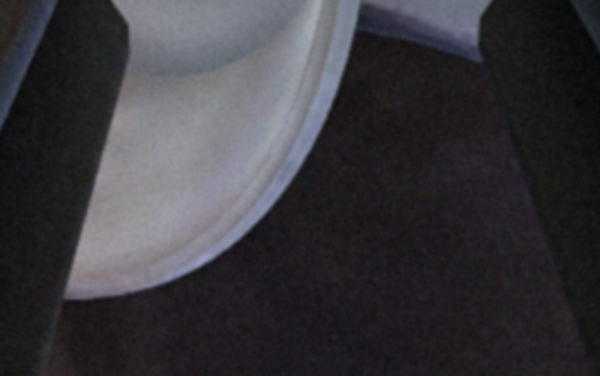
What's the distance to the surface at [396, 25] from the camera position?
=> approx. 20.1 centimeters
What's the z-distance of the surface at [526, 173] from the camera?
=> approx. 10.4 centimeters
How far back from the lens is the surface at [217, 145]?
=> approx. 18.4 centimeters
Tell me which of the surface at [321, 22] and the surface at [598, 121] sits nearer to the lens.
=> the surface at [598, 121]
